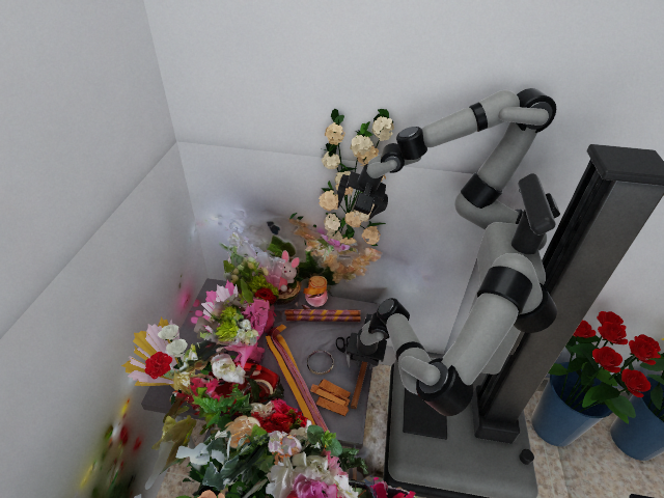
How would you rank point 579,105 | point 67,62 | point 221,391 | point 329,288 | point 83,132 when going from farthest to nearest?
point 329,288 → point 221,391 → point 579,105 → point 83,132 → point 67,62

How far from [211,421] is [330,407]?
0.338 metres

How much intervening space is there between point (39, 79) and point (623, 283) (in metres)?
1.633

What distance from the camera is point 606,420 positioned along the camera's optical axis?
173.3 cm

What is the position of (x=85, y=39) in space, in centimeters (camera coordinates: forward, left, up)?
(87.6, 49.9, 42.3)

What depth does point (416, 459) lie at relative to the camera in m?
1.407

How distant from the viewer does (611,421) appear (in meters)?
1.730

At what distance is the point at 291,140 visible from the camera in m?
1.239

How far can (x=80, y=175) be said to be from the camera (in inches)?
35.93

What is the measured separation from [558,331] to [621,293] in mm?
493

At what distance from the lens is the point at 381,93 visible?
3.636 feet

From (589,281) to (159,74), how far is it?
119.2cm

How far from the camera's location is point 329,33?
1.033m

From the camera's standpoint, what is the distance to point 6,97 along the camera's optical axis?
0.716 m

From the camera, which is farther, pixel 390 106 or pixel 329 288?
pixel 329 288

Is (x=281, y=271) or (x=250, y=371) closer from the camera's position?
(x=250, y=371)

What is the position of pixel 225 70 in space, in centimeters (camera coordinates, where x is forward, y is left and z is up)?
(113.3, 27.8, 46.8)
